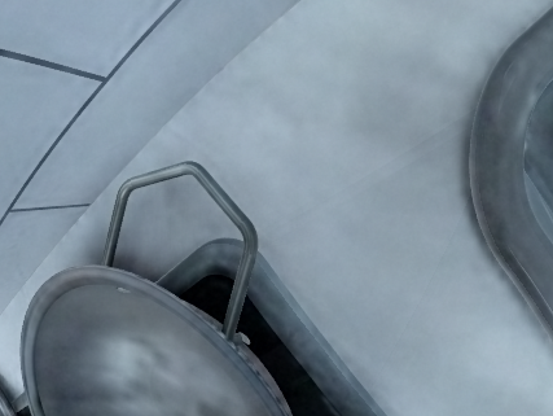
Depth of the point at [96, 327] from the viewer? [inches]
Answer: 4.5in
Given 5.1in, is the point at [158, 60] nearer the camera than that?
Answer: Yes
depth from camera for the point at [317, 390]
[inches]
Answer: 4.2in
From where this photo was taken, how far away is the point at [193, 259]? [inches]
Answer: 4.5in
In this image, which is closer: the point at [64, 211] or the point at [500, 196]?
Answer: The point at [500, 196]
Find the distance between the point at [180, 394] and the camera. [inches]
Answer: 4.6in
